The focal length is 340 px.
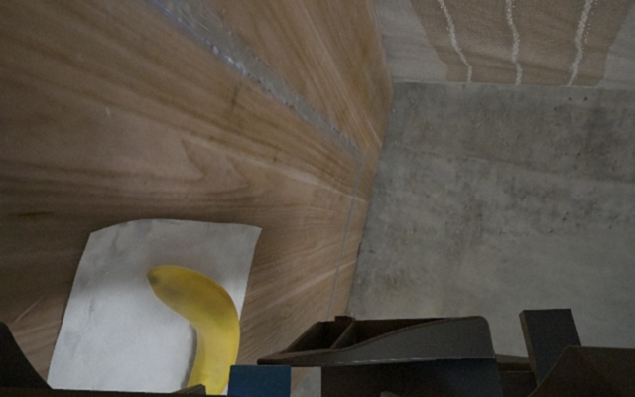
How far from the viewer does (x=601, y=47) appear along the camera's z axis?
2.093ft

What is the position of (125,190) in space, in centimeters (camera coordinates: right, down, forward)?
(-11.5, -0.5, 20.4)

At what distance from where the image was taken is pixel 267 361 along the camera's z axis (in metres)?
0.15

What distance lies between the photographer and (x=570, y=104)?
35.18 inches

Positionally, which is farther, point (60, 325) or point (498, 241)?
point (498, 241)

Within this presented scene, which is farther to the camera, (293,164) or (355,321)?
(293,164)

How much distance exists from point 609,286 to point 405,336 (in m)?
0.95

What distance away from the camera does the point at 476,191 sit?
93.9cm

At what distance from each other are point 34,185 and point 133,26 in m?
0.10

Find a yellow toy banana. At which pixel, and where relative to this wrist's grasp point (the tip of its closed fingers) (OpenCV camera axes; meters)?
(196, 289), offset (-0.074, -0.021, 0.094)

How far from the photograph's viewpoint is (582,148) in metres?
0.88

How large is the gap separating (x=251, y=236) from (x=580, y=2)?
23.99 inches

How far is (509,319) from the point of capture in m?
0.89

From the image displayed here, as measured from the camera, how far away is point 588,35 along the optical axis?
23.81 inches

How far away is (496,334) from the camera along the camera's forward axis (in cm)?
89.6

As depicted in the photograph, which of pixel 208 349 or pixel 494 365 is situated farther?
pixel 208 349

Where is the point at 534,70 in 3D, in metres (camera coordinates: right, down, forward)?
(0.502, -0.295, 0.792)

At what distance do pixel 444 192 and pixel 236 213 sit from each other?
0.77 metres
